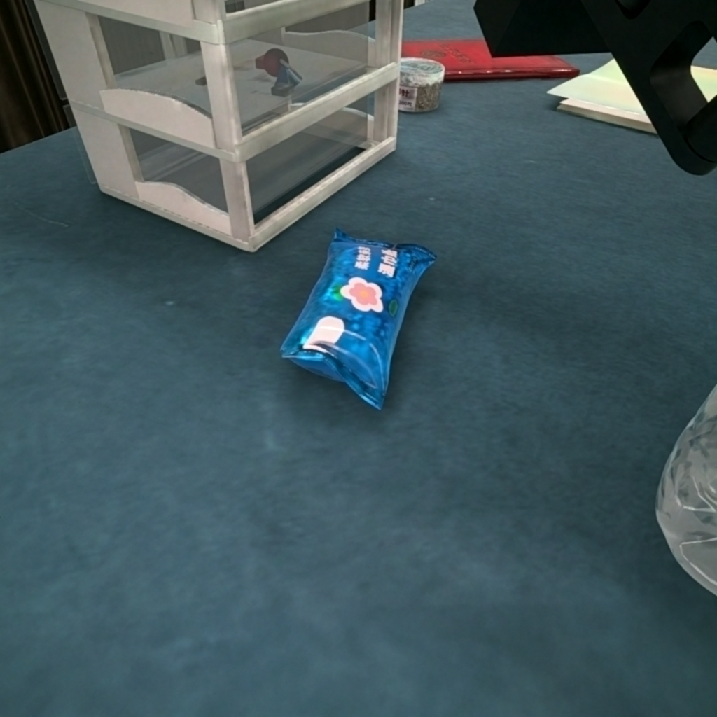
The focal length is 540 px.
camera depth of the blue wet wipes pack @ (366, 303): 10.5 inches
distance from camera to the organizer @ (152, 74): 12.7 inches
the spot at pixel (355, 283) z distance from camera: 11.0 inches
